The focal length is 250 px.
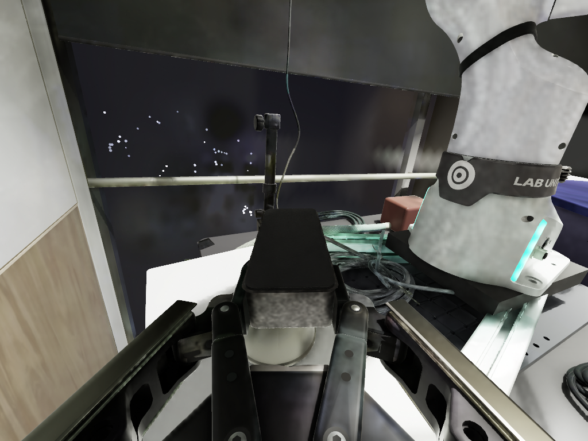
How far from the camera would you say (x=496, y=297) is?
10.75 inches

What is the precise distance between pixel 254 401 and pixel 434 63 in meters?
1.60

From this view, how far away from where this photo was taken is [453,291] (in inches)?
12.30

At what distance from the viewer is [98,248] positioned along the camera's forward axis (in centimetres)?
90.5

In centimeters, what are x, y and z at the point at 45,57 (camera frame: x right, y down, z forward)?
(-65.9, -43.4, 66.1)

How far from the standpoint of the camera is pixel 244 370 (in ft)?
0.27

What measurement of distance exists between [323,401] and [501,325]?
289 mm

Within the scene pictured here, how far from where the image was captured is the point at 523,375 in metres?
0.27

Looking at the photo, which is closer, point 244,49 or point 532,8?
point 532,8

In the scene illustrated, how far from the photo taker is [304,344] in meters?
0.20

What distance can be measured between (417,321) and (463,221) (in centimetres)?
25.1

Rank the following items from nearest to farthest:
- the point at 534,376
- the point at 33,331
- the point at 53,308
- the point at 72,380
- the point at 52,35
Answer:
the point at 534,376 → the point at 33,331 → the point at 53,308 → the point at 72,380 → the point at 52,35

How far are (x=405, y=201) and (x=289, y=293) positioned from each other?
51.9 centimetres

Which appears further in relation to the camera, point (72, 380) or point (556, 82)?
point (72, 380)

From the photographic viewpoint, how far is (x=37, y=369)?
1.720 feet

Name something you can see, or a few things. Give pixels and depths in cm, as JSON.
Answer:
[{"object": "grey cable coil", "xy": [383, 295], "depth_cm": 32.2}, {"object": "black rectangular block", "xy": [294, 247], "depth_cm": 17.0}]

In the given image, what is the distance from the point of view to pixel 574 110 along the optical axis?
23.8 centimetres

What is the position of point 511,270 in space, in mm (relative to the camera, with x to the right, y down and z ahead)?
(249, 58, 285)
